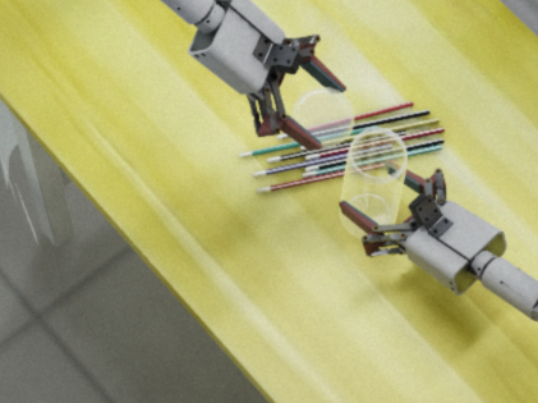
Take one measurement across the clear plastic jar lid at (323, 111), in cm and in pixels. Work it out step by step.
Actual size ≈ 7.2 cm
Edge pixels: (304, 93), (348, 135)
Size in the image = √((348 − 304)² + (135 − 93)²) = 61 px
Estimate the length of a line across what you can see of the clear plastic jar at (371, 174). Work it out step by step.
Actual size ≈ 6.9 cm
Edge pixels: (345, 169), (403, 180)
Size in the image = √((403 − 345)² + (180 − 169)²) = 59 px
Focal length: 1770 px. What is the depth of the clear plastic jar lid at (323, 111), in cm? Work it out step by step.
Distance from the camera = focal length × actual size ÷ size in the image = 1770 × 7.2 ÷ 61 = 208.9 cm
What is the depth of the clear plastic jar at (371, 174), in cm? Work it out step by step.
Distance from the camera = focal length × actual size ÷ size in the image = 1770 × 6.9 ÷ 59 = 207.0 cm
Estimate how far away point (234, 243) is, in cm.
218.6
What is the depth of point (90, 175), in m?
2.22
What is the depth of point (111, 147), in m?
2.24
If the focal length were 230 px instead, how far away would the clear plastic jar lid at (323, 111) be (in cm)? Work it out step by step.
Distance from the camera = focal length × actual size ÷ size in the image = 230 × 7.2 ÷ 61 = 27.1 cm
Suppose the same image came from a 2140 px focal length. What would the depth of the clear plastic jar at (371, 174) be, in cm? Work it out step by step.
Distance from the camera = focal length × actual size ÷ size in the image = 2140 × 6.9 ÷ 59 = 250.3 cm
